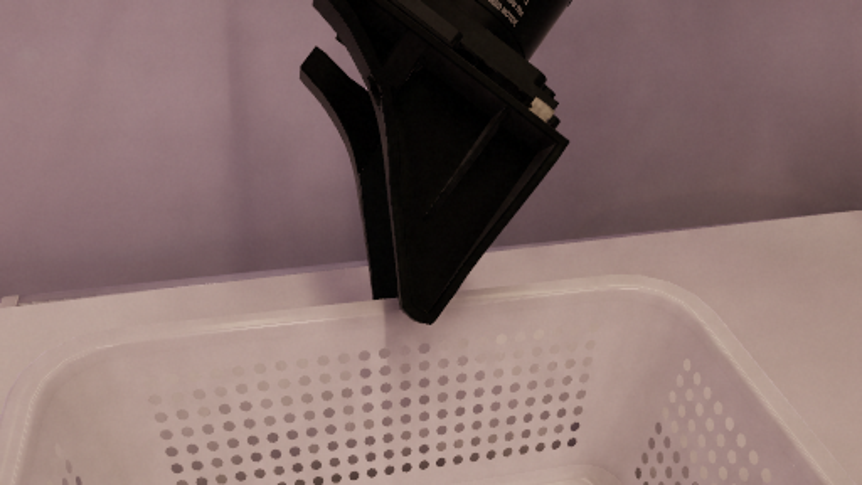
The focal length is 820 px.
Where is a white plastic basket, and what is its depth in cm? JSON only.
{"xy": [643, 346], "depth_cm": 35.1}
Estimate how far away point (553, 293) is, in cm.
34.1
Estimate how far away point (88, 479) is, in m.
0.30
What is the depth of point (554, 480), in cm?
36.9
